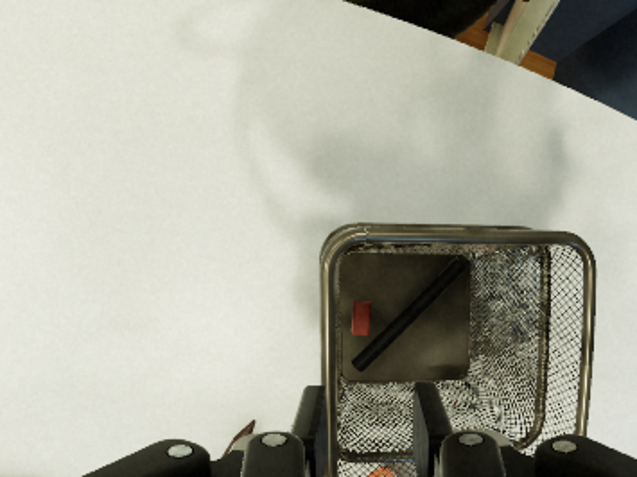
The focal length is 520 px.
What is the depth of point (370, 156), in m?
0.309
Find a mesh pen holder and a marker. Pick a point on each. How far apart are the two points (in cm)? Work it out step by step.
Mesh pen holder: at (393, 257), depth ~ 27.5 cm
Marker: at (453, 273), depth ~ 26.9 cm
Difference across the image ~ 3.2 cm
Depth difference = 27.5 - 26.9 = 0.6 cm
Total distance = sqrt(difference across the image**2 + depth difference**2) = sqrt(3.2**2 + 0.6**2) = 3.3 cm
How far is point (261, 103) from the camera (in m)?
0.302
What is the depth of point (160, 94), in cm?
29.5
